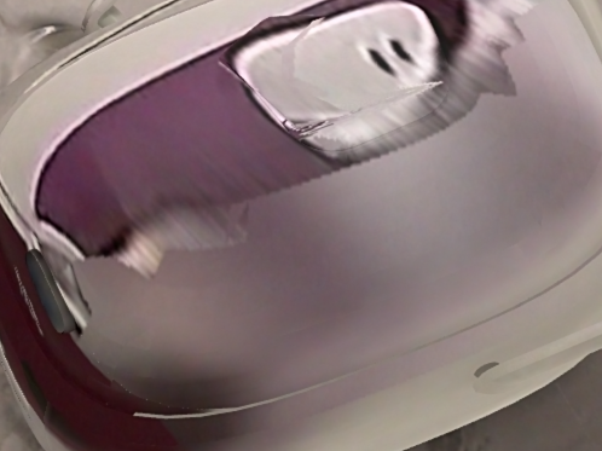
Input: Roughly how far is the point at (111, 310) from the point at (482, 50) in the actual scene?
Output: Approx. 0.2 metres
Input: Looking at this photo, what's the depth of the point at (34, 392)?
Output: Approx. 1.7 metres
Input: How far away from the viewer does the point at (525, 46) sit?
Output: Approx. 1.7 metres
